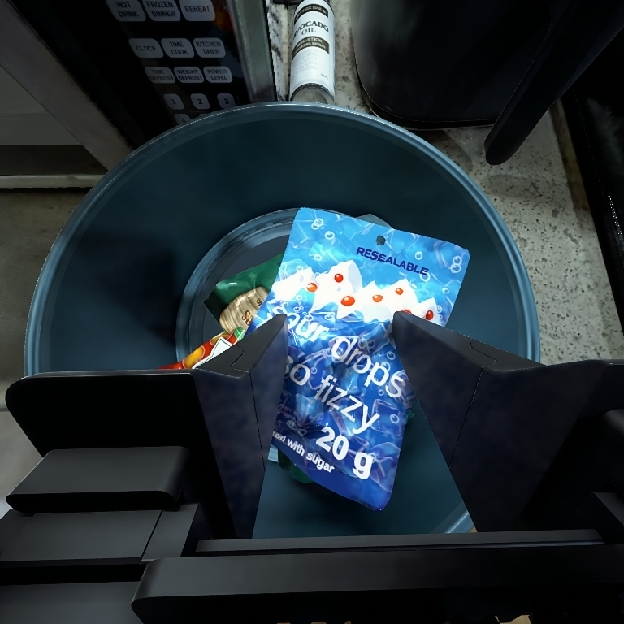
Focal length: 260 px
Checking: how far is the spot at (425, 514) from my camera right now? Roughly is fine.
15 cm
What is the Euclidean distance between the spot at (83, 282) and the spot at (376, 430)? Roughly is fine.
21 cm
Is the spot at (117, 564) farther from the camera than the spot at (81, 311)? Reply YES or NO.
NO
